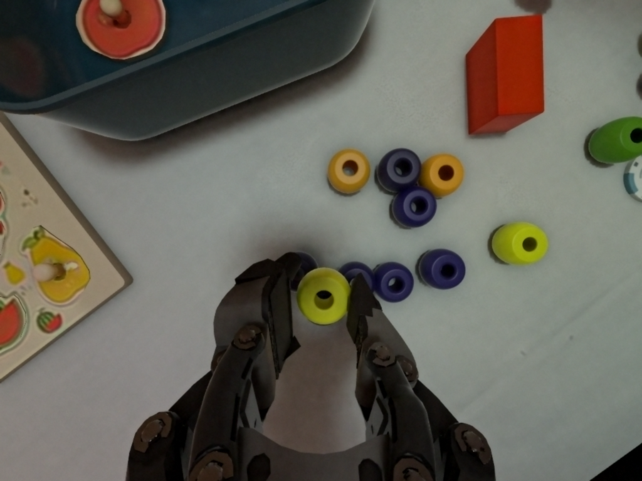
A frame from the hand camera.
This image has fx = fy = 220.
The z-distance from the camera to the red block seen at (x=498, y=99) is 14 cm.
From the viewpoint of this photo, the wooden fruit puzzle board seen at (x=38, y=190) is 17 cm away.
In the depth comparison of the orange bead seen at (x=340, y=178) and the yellow bead seen at (x=332, y=279), the closer one is the yellow bead.
Along the camera's viewing axis, the surface at (x=503, y=378) is 18 cm out.
